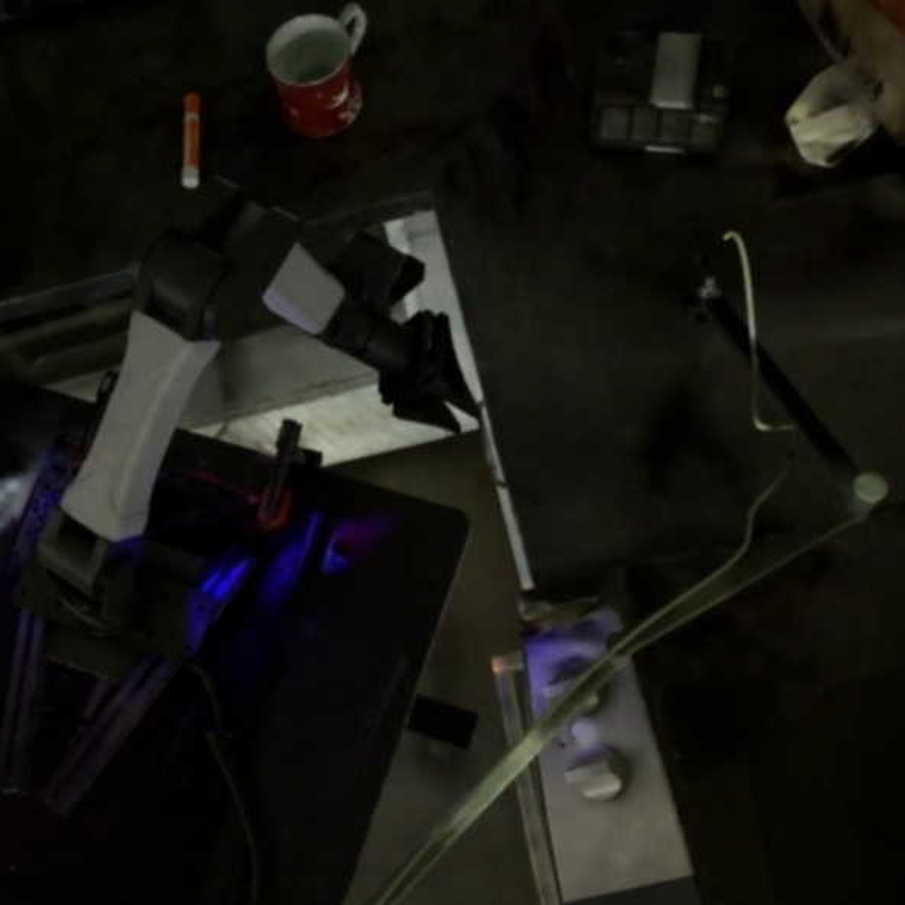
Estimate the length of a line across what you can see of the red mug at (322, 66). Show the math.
Actual size ≈ 12.7 cm
Edge pixels: (309, 14), (338, 130)
Apparent size = √((338 - 309)² + (130 - 14)²) = 120 px
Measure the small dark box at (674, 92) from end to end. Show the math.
Actual size ≈ 13.0 cm
Edge pixels: (593, 86), (728, 96)
Apparent size = √((728 - 593)² + (96 - 86)²) = 135 px
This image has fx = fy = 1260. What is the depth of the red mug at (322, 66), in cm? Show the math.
Depth = focal length · actual size / apparent size = 1260 · 12.7 / 120 = 133.3 cm
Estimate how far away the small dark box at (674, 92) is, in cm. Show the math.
Depth = focal length · actual size / apparent size = 1260 · 13.0 / 135 = 121.3 cm
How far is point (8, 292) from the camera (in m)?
1.428
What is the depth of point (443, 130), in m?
1.391
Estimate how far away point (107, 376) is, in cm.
131.6
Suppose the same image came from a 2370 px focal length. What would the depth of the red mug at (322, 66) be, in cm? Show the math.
Depth = focal length · actual size / apparent size = 2370 · 12.7 / 120 = 250.8 cm
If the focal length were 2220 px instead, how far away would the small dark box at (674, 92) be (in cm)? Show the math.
Depth = focal length · actual size / apparent size = 2220 · 13.0 / 135 = 213.8 cm
